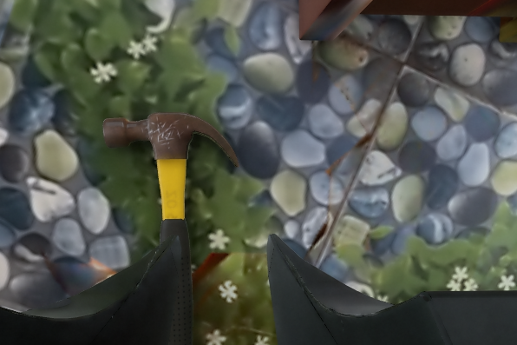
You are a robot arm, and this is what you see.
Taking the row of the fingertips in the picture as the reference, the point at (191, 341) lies below it.
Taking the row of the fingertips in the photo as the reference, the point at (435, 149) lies above it.
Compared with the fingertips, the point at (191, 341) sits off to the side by 4.6 cm left.
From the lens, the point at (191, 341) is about 35.7 cm away.
